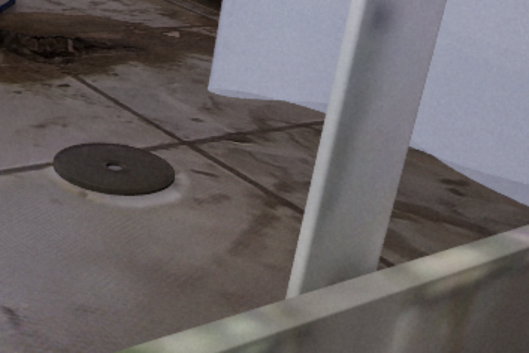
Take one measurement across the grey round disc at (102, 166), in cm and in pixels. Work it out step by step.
Actual size ≈ 8.3 cm
Endpoints: (54, 160), (174, 177)
Size in the image = √((174 − 54)² + (177 − 160)²) = 121 px
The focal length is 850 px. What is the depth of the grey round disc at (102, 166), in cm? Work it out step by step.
Distance = focal length × actual size / size in the image = 850 × 8.3 / 121 = 58.3 cm
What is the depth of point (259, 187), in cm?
59.1
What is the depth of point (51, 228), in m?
0.50
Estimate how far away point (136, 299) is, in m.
0.44
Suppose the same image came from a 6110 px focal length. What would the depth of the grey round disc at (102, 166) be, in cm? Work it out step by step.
Distance = focal length × actual size / size in the image = 6110 × 8.3 / 121 = 419.1 cm
